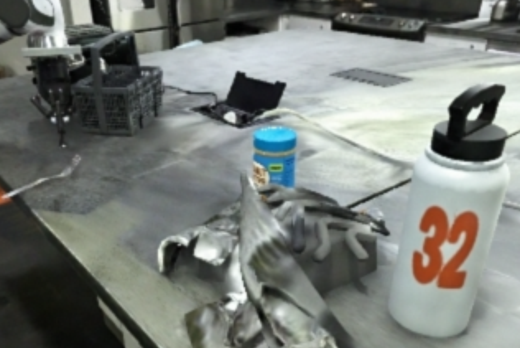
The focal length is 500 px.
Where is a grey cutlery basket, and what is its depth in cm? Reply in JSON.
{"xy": [117, 109], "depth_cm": 120.1}
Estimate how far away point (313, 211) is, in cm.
69.2
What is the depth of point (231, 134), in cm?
121.9
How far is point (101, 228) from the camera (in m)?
0.84
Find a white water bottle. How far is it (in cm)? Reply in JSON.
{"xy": [443, 187], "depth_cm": 49.9}
